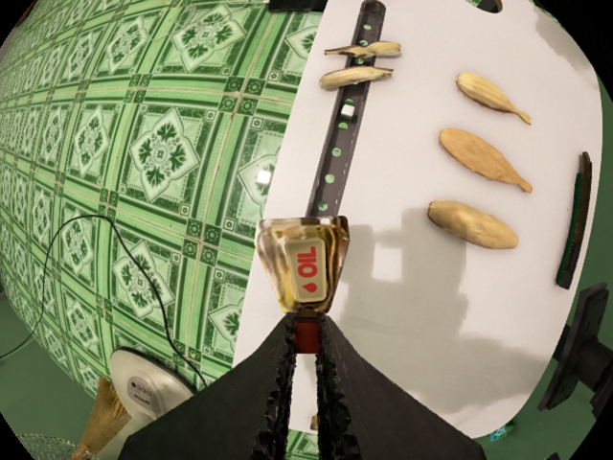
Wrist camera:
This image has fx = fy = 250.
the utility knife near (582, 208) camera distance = 14.1cm
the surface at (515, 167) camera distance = 15.8cm
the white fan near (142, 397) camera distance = 44.5cm
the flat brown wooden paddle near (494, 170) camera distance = 15.3cm
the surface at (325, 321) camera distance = 8.2cm
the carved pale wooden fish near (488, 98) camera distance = 14.6cm
